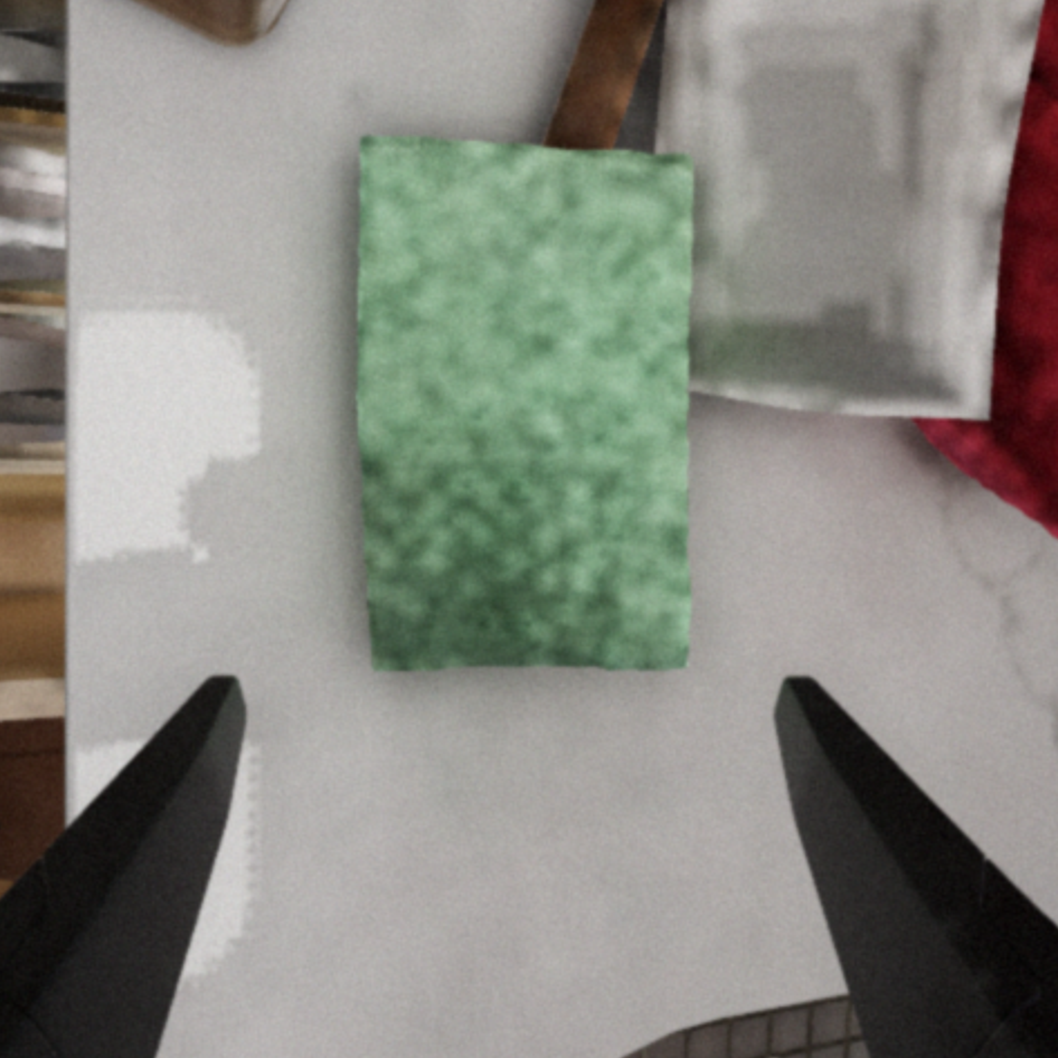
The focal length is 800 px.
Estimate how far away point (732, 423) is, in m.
0.208
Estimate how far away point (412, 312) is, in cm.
16.4
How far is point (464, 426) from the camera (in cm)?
16.6
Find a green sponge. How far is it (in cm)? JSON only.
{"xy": [535, 383], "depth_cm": 16.6}
